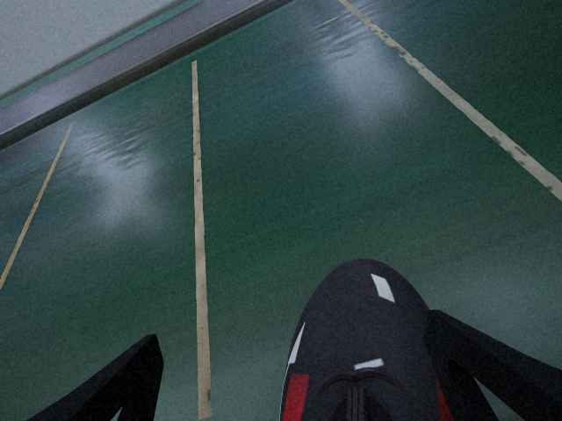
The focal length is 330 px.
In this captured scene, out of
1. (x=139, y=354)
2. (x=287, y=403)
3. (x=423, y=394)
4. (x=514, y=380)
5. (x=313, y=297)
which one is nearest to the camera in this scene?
(x=514, y=380)

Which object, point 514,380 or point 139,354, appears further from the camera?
point 139,354

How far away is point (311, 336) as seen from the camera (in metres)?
0.18

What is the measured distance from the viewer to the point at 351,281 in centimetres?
18.4

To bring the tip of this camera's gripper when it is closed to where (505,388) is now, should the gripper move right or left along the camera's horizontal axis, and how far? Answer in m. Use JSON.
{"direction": "right", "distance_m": 0.045}

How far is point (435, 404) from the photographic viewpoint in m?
0.14

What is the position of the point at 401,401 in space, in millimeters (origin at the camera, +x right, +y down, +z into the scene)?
(51, 81, 141)

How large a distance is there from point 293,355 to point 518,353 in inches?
4.87

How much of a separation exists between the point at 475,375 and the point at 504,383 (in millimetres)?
11

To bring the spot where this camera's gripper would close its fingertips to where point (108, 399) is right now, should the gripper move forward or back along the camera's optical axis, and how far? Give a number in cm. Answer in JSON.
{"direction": "back", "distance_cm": 3.1}

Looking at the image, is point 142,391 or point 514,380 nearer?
point 514,380

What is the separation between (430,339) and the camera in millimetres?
107

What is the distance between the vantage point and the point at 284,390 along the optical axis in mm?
173

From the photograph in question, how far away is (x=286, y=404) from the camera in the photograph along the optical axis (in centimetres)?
16.5

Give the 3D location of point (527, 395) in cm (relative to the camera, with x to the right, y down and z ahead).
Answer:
(4.9, 3.7, 6.6)

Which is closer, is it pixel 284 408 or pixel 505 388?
pixel 505 388

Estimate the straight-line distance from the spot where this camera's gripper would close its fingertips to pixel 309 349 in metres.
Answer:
0.07

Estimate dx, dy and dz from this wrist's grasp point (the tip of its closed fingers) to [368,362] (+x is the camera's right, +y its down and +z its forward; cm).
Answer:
(3.7, 2.9, 4.6)

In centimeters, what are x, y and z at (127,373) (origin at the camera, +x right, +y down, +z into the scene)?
(-4.1, 4.4, 8.9)

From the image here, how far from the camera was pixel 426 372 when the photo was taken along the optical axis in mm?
150

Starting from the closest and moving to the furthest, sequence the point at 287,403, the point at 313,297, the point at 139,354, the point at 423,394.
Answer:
the point at 139,354
the point at 423,394
the point at 287,403
the point at 313,297

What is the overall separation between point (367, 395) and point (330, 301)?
0.158 ft

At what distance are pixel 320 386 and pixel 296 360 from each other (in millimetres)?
22

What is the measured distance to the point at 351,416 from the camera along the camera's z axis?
0.441 feet

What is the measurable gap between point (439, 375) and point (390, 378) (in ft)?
0.17

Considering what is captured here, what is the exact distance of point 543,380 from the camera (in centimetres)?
6.5

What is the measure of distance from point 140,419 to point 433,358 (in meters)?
0.09
